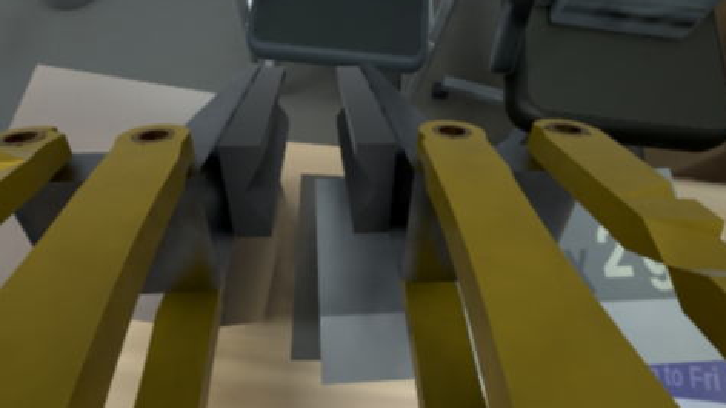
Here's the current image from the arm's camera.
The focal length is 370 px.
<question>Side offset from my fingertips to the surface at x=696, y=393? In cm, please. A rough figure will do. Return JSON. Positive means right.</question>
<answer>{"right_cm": 28}</answer>
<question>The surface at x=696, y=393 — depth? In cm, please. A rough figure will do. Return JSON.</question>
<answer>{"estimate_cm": 28}</answer>
